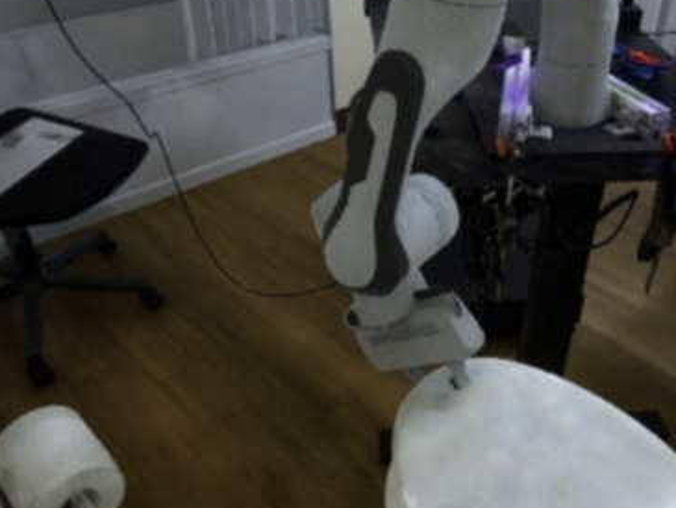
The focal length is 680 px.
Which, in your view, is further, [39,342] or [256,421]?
[39,342]

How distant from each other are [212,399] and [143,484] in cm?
24.3

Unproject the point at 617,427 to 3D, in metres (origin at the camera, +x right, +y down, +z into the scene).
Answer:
(0.359, 0.224, 0.829)

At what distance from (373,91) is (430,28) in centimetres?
7.7

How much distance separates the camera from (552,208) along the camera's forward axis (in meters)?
1.027

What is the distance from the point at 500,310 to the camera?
1600mm

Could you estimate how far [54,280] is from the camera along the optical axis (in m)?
1.845

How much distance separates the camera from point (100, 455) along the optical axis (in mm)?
861

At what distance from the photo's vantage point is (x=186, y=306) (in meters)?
1.905

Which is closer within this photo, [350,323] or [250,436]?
[350,323]

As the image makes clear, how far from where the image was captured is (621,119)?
0.993 metres

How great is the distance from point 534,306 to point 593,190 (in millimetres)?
242

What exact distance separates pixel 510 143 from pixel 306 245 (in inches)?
49.37

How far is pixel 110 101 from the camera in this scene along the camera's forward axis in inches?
83.76

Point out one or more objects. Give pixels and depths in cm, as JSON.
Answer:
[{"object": "office chair", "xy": [30, 151], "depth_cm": 168.5}]

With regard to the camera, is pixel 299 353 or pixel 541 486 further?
pixel 299 353

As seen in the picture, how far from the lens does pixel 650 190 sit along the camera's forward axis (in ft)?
7.506

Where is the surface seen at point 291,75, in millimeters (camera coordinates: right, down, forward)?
(-159, -646, 2493)
